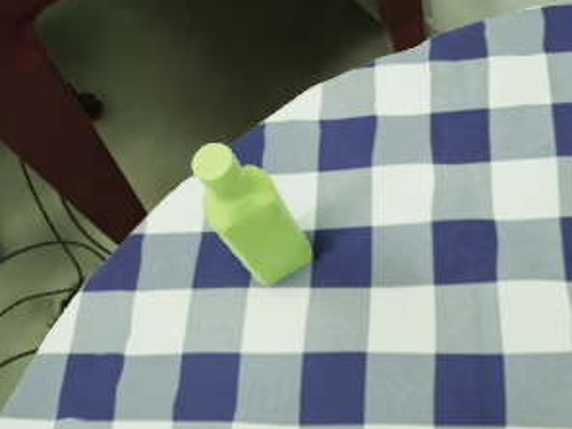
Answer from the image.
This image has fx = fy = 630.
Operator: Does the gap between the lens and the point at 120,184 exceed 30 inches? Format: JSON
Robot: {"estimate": true}
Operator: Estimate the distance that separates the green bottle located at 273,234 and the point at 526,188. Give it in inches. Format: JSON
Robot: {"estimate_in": 6.6}
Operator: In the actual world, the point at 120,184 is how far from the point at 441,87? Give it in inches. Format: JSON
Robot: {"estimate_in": 30.3}
